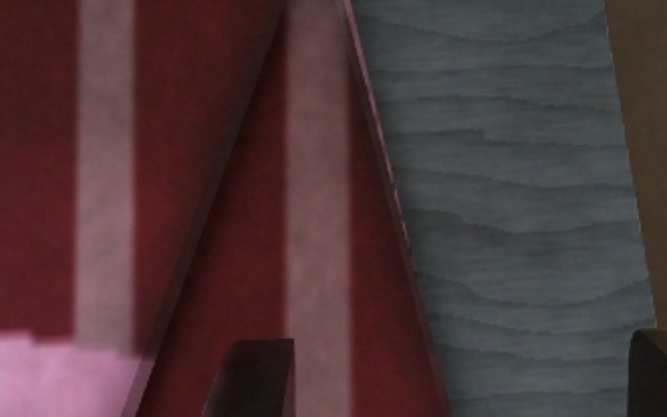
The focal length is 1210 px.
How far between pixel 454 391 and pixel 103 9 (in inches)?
2.46

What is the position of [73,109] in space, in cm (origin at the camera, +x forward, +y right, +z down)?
(14.2, -3.0, -1.2)

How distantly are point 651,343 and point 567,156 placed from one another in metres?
0.054

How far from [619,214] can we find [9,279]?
7.5 centimetres

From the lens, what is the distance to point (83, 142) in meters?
0.141

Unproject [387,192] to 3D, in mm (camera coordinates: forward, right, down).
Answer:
(145, 6, -2)

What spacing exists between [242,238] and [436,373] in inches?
1.08

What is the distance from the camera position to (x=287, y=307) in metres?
0.141

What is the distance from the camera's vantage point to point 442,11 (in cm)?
15.9

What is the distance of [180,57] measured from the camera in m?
0.144

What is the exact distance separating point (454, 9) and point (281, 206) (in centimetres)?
3.8

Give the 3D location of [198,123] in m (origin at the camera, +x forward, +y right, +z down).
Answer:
(0.142, -0.016, -0.010)

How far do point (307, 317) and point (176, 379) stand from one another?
1.7 centimetres

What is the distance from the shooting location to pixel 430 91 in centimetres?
15.7

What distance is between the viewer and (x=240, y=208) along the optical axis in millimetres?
144

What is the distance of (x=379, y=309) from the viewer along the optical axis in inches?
5.56

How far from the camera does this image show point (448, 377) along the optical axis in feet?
0.487

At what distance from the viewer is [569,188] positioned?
0.505 feet
